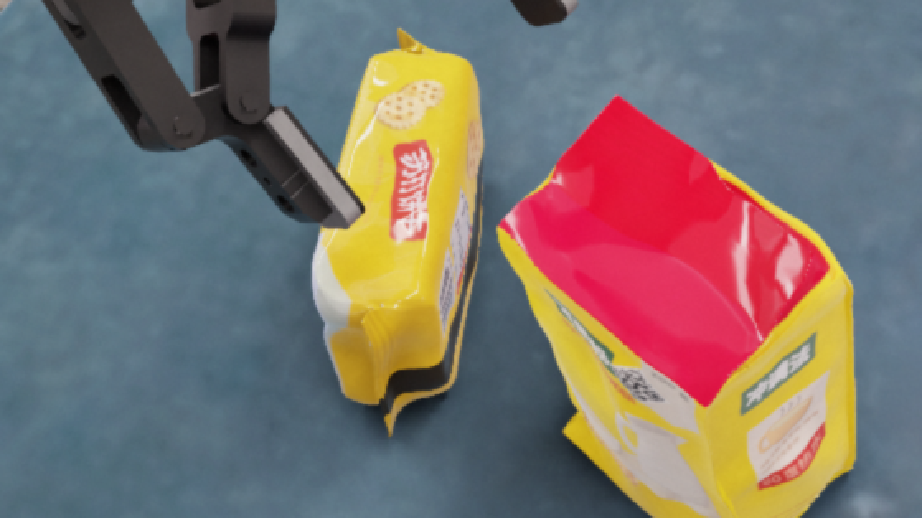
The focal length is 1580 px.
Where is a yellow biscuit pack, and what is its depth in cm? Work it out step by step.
Location: (413, 103)
Opposite edges: (368, 403), (434, 51)
Span in pixels = sqrt((434 - 368)^2 + (403 - 51)^2) = 358 px
Actual span ≈ 15.0 cm
Depth = focal length * actual span / span in pixels = 1580 * 15.0 / 358 = 66.2 cm
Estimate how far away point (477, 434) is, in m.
0.662
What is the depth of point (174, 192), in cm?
75.6
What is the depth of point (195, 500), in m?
0.657
